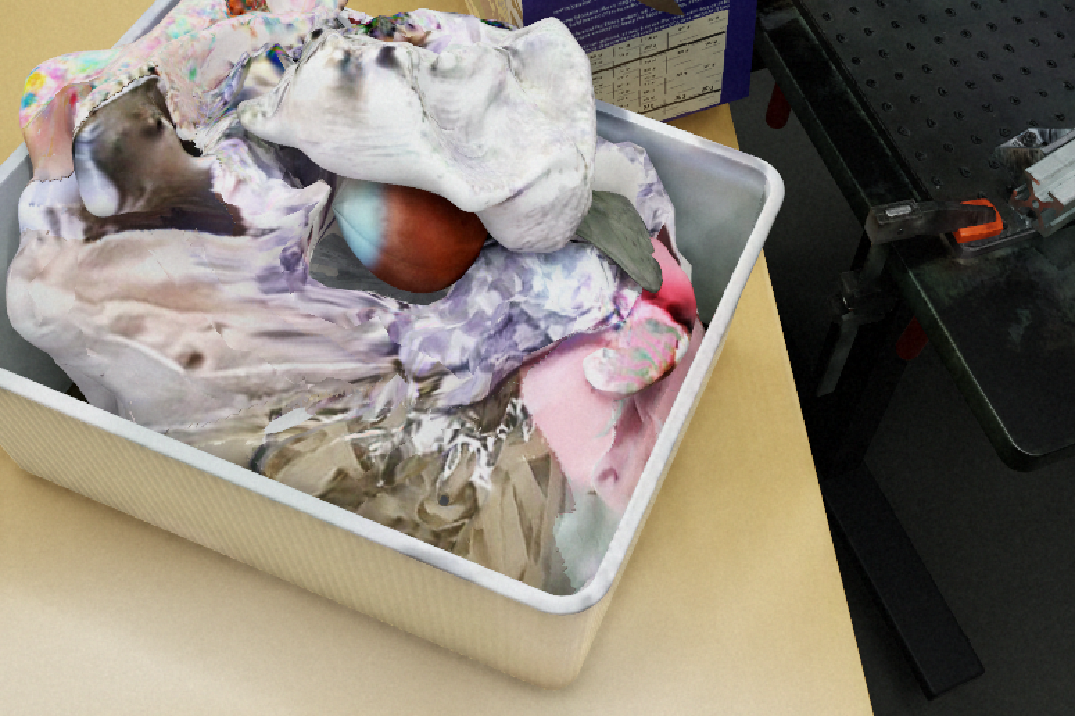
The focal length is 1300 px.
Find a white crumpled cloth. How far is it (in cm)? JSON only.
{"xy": [523, 90], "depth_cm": 70.2}
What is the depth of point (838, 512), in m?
1.528
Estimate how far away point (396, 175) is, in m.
0.646
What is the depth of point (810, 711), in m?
0.735
